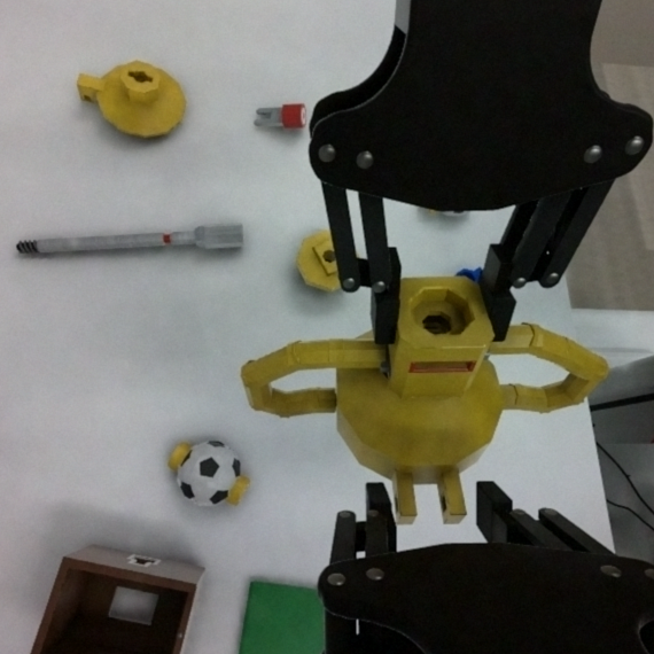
Operator: Measure how far the soccer ball located at (203,483) and the lid located at (131,98) are from each other. (Unit: meters)
Robot: 0.314 m
Operator: Need the farther of the yellow curved segmented bar located at (558,395) and the lid located at (131,98) from the camera.
Robot: the lid
Operator: What's the distance to the rod located at (215,239) from the camera position? (Unit: meters)
Robot: 0.375 m
Operator: Is it the soccer ball located at (203,483) or the surface at (308,18) that's closer to the camera?
Robot: the soccer ball located at (203,483)
Operator: Tell me whether the surface at (398,126) is closer to the camera than the surface at (308,384).
Robot: yes
Operator: Depth-wise, which is further back, the surface at (36,103) or the surface at (14,396)?
Robot: the surface at (36,103)
